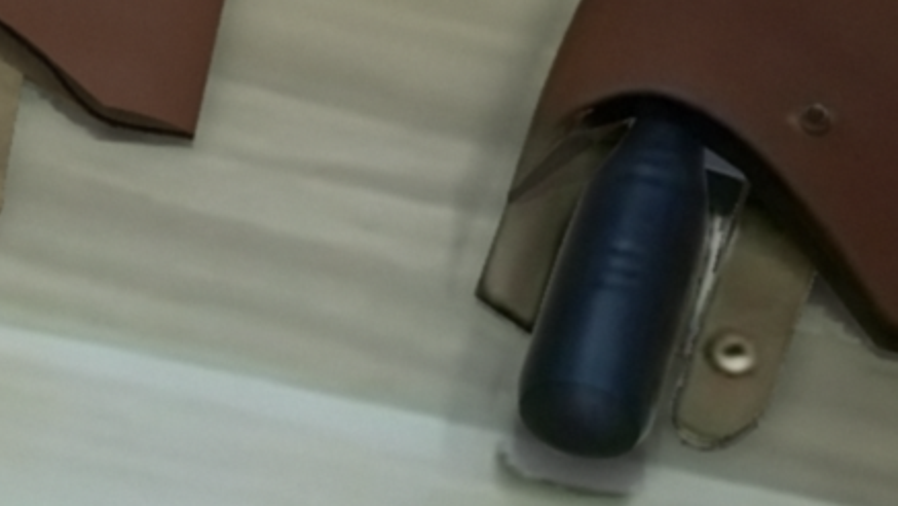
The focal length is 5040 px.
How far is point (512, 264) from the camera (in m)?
1.170
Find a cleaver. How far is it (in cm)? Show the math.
Position in the image: (652, 217)
Endpoints: (555, 261), (686, 312)
Size in the image = √((686 − 555)² + (312 − 261)²) = 141 px
True size ≈ 3.2 cm
Depth = focal length × true size ÷ size in the image = 5040 × 3.2 ÷ 141 = 114.4 cm
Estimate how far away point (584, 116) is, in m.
1.170
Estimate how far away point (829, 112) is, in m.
1.171
